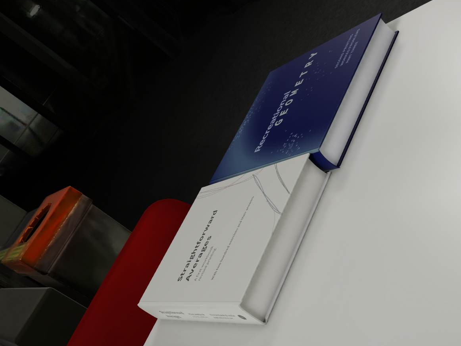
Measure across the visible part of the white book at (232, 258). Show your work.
Physical span ≈ 19.8 cm
Edges: (198, 321), (286, 160)
Span in pixels = √((286 − 198)² + (321 − 160)²) = 183 px
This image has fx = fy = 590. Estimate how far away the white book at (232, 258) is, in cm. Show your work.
Distance = focal length × physical span / span in pixels = 590 × 19.8 / 183 = 63.8 cm
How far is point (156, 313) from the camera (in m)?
0.721
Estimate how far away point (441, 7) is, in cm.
67.8
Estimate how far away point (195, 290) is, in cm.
63.4
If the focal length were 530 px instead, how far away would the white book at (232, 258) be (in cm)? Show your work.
Distance = focal length × physical span / span in pixels = 530 × 19.8 / 183 = 57.3 cm
